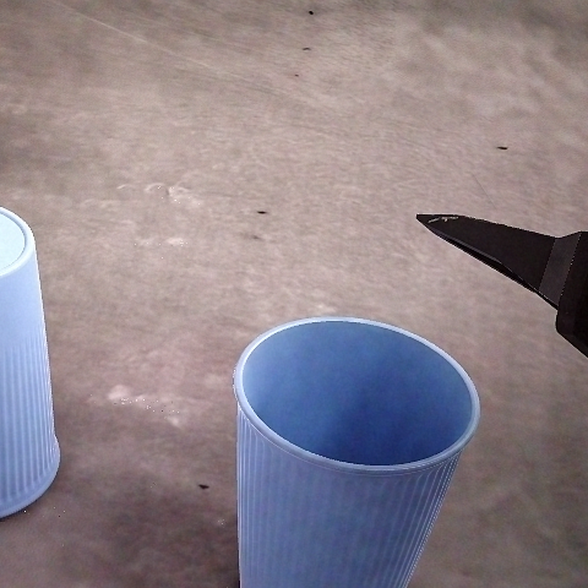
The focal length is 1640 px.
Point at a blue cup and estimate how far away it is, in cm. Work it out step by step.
Location: (353, 497)
Opposite edges: (237, 452), (461, 452)
Apparent size = 461 − 237 = 224 px
Actual size ≈ 7.5 cm
Distance = focal length × actual size ÷ apparent size = 1640 × 7.5 ÷ 224 = 54.9 cm
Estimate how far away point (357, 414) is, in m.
0.601
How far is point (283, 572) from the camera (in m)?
0.562
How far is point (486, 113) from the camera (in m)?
0.946
